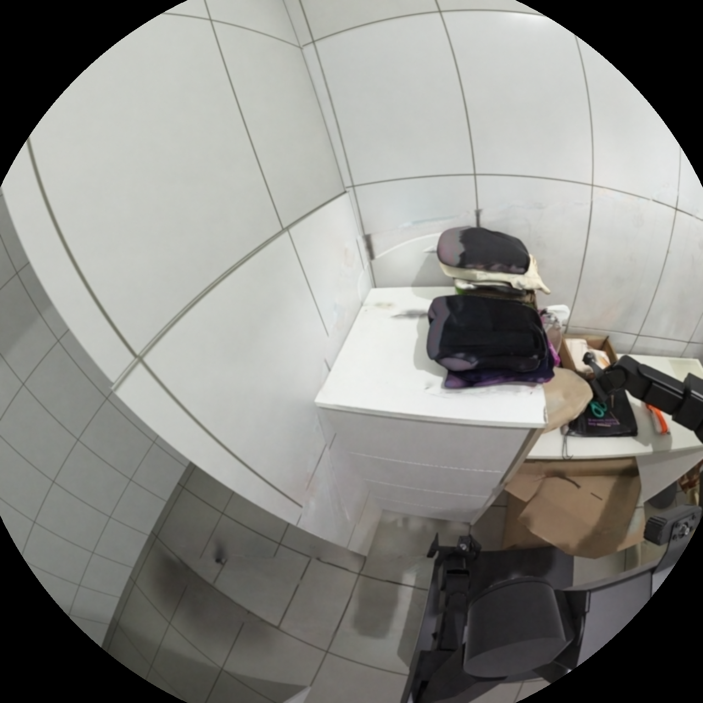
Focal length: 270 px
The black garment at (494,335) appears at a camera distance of 46.2 centimeters.
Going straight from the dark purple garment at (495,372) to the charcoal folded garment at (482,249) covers 27.0 centimeters.
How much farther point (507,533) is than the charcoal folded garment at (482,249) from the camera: 37.5 centimeters.
